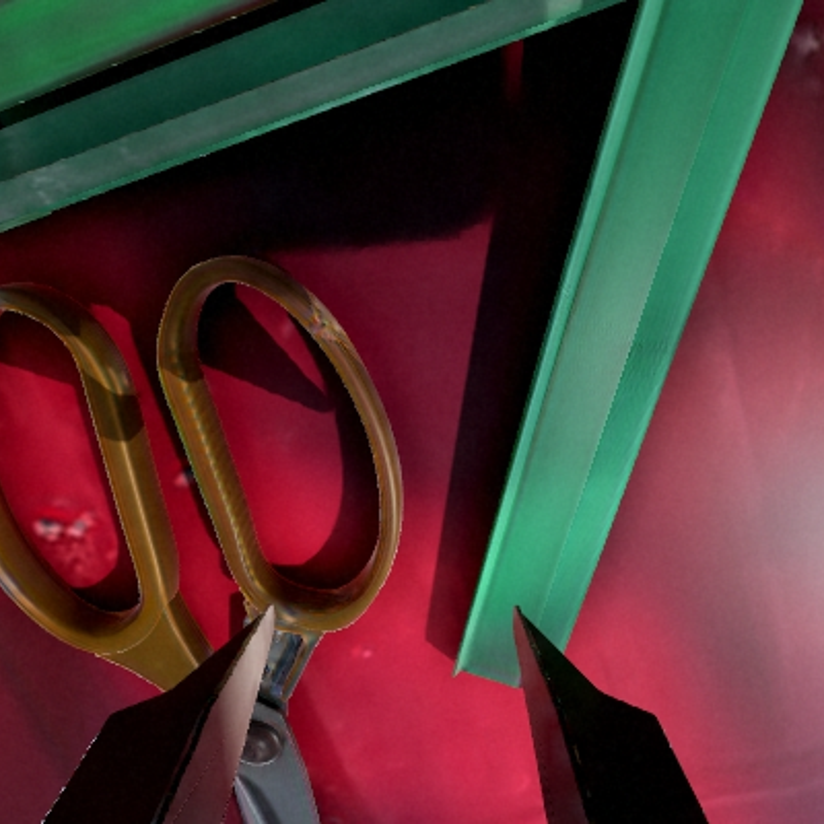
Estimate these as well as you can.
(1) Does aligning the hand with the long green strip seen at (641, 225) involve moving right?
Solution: yes
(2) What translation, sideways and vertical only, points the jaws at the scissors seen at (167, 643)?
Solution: 2.3 inches to the left and 1.3 inches down, then it's aligned.
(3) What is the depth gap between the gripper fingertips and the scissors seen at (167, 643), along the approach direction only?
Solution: The scissors seen at (167, 643): 1.5 inches.
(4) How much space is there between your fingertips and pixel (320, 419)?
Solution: About 2.2 inches from pixel (320, 419).
